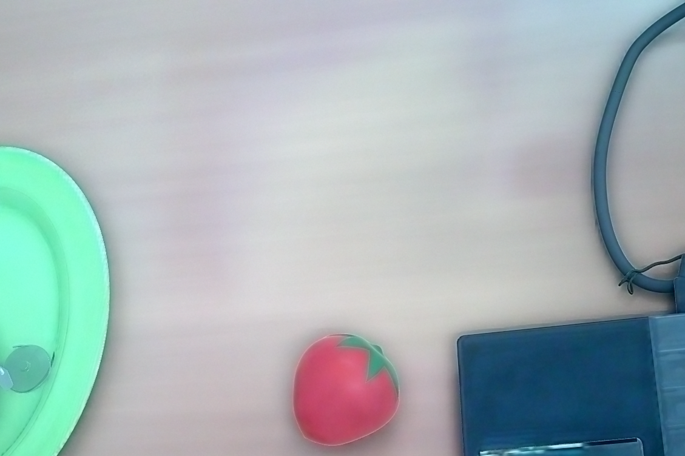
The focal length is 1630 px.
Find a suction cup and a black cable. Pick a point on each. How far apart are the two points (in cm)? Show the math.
Suction cup: at (28, 367), depth ≈ 86.4 cm
Black cable: at (647, 283), depth ≈ 80.7 cm
Gap across the image ≈ 32.0 cm
Depth gap = 86.4 − 80.7 = 5.7 cm
Total distance = √(gap across the image² + depth gap²) = √(32.0² + 5.7²) = 32.5 cm
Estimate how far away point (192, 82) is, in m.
0.93
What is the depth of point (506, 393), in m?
0.79
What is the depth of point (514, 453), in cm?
77.5
